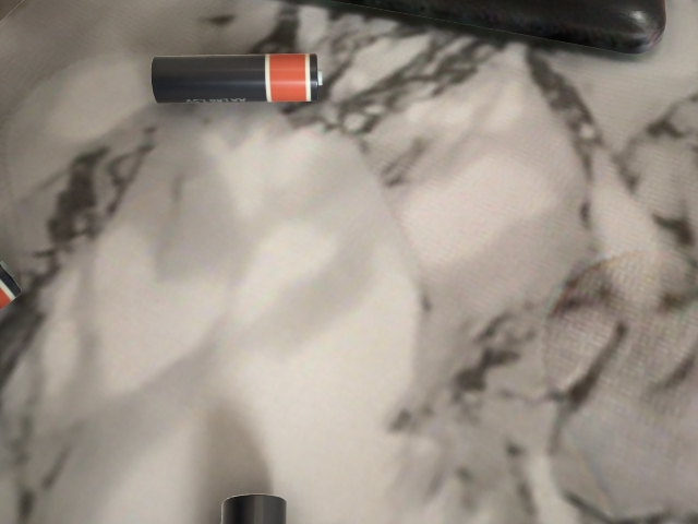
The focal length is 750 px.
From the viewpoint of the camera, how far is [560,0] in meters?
0.238

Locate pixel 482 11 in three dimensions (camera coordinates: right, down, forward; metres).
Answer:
(0.043, -0.080, 0.240)

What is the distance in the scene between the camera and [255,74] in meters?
0.219

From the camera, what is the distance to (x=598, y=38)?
23.8 cm

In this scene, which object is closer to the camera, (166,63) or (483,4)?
(166,63)

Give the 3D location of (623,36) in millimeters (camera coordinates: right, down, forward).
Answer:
(86, -71, 235)

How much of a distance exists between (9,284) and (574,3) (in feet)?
0.609

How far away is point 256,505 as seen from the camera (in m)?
0.157

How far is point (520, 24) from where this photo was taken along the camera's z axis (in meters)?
0.240

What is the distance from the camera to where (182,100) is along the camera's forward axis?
22.4cm

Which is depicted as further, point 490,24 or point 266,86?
point 490,24

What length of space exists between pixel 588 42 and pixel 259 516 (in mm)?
177

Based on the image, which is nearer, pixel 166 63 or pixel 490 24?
pixel 166 63

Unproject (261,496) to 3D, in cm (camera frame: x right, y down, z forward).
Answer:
(-1.9, 4.9, 15.8)

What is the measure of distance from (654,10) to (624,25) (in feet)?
0.039

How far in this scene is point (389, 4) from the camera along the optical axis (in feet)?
0.803

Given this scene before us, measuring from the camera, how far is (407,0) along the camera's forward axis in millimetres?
243

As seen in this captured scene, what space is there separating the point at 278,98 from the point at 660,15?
123 mm

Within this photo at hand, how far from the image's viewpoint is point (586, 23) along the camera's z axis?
0.236m

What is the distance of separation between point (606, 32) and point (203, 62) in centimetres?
12.6

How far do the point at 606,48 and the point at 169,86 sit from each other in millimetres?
138
